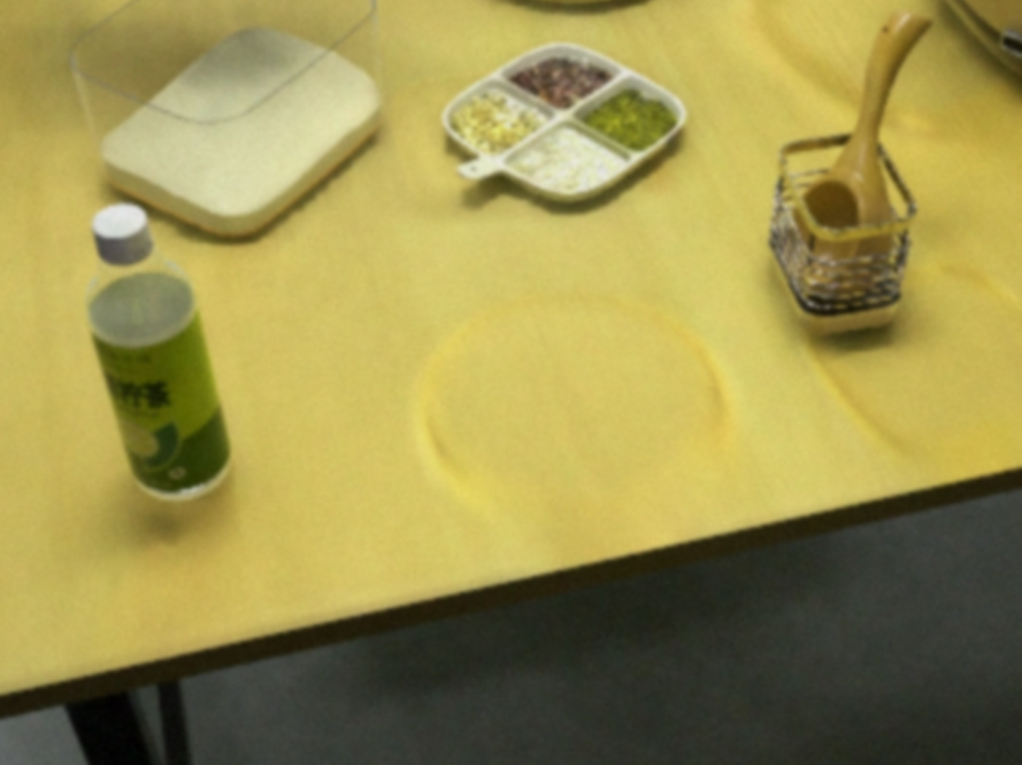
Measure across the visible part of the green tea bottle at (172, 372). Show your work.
Actual span ≈ 6.4 cm
Edges: (105, 389), (210, 364)
Span in the image = √((210 − 105)² + (389 − 364)²) = 108 px
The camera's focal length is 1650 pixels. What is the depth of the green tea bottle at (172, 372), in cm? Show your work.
Depth = focal length × actual span / span in the image = 1650 × 6.4 / 108 = 97.8 cm
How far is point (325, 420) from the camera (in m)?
1.119
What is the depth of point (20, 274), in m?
1.211
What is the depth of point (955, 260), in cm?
124.7
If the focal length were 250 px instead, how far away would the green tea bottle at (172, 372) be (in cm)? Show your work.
Depth = focal length × actual span / span in the image = 250 × 6.4 / 108 = 14.8 cm
